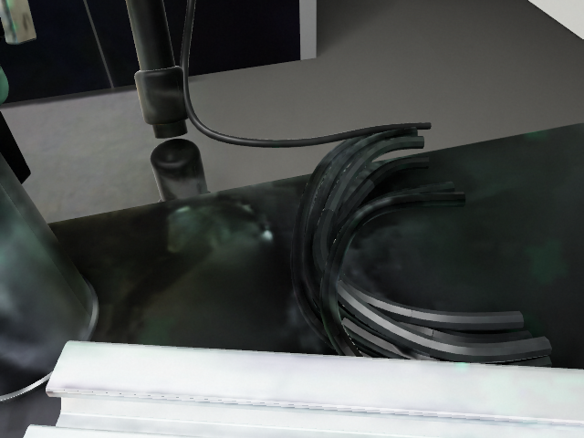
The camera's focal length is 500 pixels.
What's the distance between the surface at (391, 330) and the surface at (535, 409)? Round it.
6 cm
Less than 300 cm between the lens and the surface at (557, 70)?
Yes
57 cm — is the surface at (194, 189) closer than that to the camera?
Yes
